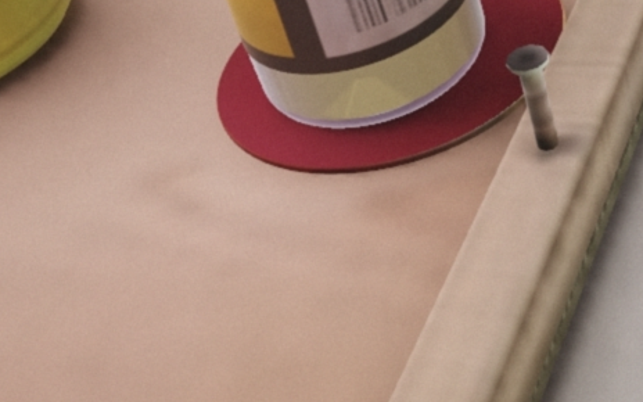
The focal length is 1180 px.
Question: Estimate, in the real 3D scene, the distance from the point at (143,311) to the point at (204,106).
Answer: About 2.8 inches.

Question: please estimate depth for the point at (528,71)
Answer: About 8.6 inches.

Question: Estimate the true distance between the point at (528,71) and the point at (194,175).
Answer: About 4.0 inches.

